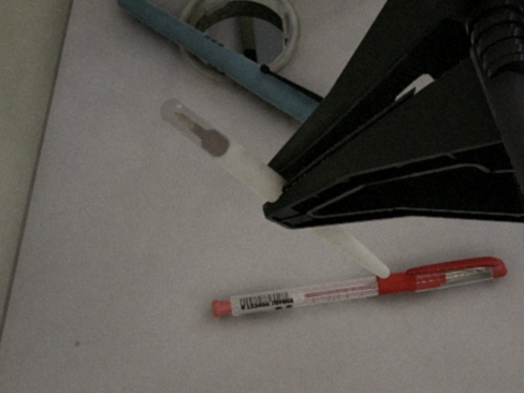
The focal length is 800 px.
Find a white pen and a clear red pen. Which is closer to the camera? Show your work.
White pen: at (267, 190), depth ≈ 20.4 cm
Clear red pen: at (288, 295), depth ≈ 39.0 cm
Depths: 20.4 < 39.0
Closer to the camera: white pen
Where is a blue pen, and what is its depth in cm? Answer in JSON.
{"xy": [141, 5], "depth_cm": 44.0}
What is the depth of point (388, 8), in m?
0.181
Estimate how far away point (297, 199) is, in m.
0.203
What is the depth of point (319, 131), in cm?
19.8
